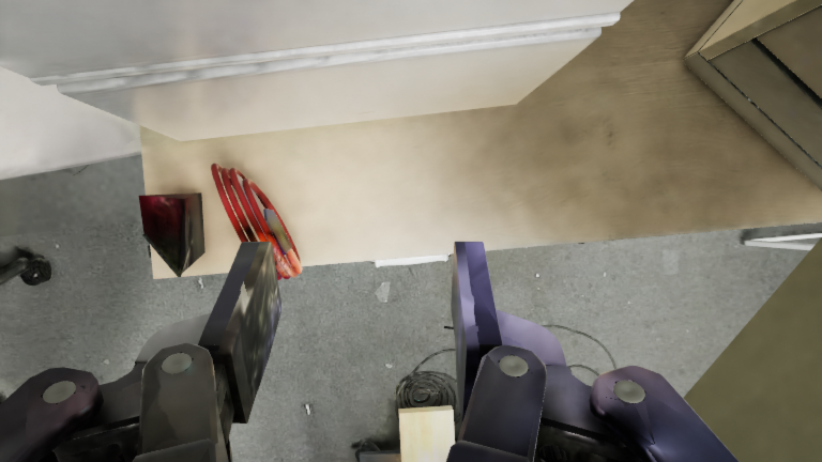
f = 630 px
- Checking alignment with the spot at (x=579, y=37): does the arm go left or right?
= right
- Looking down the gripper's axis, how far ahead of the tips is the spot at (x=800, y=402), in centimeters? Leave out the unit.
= 4.8
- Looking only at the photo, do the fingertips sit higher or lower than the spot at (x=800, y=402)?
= Higher
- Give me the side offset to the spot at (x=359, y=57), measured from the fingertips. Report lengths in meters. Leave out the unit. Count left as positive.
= 0.025
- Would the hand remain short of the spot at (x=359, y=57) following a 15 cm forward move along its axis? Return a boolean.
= True
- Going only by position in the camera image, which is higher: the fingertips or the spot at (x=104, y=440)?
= The fingertips
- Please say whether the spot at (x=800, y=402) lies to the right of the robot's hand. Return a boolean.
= True
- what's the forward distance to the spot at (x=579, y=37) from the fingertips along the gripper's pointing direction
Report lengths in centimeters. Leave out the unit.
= 32.4
